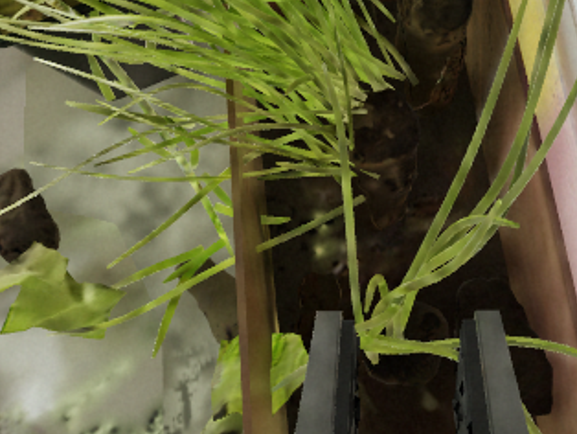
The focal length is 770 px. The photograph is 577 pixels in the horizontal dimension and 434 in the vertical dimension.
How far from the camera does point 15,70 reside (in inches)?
13.65

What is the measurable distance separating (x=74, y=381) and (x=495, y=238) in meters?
0.17

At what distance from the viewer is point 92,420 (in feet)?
0.99

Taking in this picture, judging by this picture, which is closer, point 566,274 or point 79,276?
point 566,274

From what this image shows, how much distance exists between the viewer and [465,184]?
306mm

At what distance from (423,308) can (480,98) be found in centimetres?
9.2

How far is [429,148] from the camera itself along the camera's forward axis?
0.31 meters

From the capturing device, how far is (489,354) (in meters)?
0.12

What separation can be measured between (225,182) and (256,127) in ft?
0.34

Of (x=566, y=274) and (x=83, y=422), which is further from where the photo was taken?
(x=83, y=422)

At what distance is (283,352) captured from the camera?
269 millimetres

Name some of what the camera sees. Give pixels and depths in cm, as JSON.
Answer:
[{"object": "green chive seedling", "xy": [386, 344], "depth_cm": 21.9}, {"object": "lettuce seedling", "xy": [28, 254], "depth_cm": 28.9}]

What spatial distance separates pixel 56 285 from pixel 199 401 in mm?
70

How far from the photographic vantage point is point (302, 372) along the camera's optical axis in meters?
0.19

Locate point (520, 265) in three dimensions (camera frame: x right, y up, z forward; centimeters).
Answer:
(8.3, -1.8, 27.2)

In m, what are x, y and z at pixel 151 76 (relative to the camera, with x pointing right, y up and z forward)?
(-0.056, 0.059, 0.328)

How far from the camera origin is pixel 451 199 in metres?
0.18
